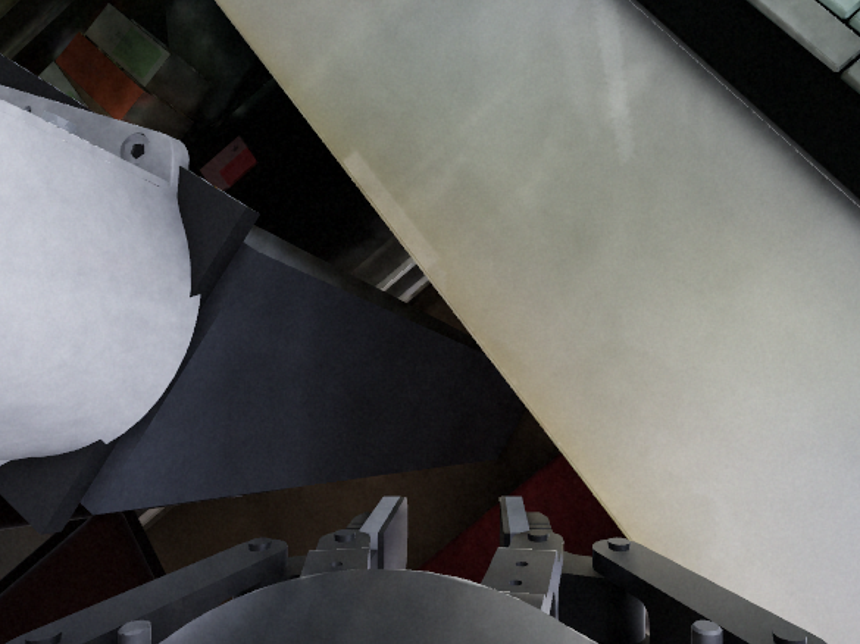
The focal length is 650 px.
Q: The grey-green carton at (137,61): how wide, in cm? Tell me briefly.
A: Best guess: 4.4 centimetres.
